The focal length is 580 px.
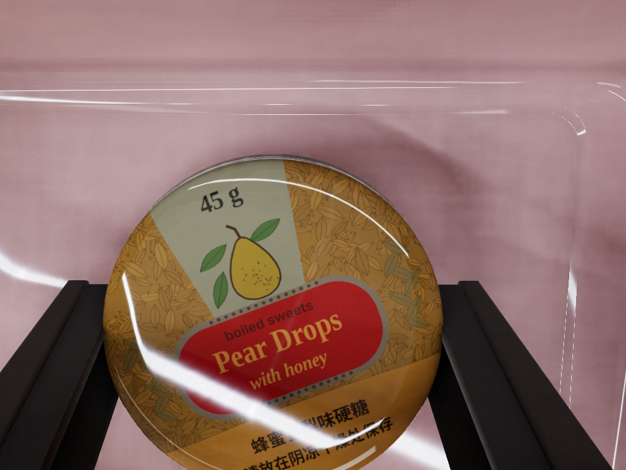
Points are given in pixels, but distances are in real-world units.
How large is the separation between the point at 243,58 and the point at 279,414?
0.080 m

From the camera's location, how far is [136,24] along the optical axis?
0.095 metres

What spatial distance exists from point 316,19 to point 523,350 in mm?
72

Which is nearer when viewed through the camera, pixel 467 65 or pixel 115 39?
pixel 115 39

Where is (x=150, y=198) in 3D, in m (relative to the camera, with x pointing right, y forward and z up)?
(-0.043, 0.152, 0.010)

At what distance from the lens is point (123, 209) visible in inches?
6.00

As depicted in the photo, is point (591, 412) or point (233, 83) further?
point (591, 412)

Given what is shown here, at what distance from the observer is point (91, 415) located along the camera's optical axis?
0.116 metres

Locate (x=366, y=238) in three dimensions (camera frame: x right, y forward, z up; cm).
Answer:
(1.0, 11.5, -0.1)

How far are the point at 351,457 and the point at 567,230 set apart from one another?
8.6 centimetres

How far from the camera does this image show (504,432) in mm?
96

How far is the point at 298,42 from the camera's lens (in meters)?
0.114

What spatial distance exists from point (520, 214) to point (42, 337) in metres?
0.121

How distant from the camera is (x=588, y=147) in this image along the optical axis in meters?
0.156

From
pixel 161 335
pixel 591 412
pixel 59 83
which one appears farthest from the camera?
pixel 591 412

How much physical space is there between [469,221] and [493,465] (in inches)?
3.08

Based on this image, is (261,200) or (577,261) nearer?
(261,200)

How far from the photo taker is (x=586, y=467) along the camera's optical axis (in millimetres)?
90

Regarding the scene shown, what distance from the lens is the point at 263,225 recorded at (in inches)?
4.48

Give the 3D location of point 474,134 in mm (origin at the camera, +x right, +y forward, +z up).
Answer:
(42, 155, 27)

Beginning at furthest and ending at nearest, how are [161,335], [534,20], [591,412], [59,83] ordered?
[591,412] > [59,83] > [161,335] > [534,20]

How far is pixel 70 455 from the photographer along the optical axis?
106 millimetres

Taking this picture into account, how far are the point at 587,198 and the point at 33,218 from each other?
0.484ft
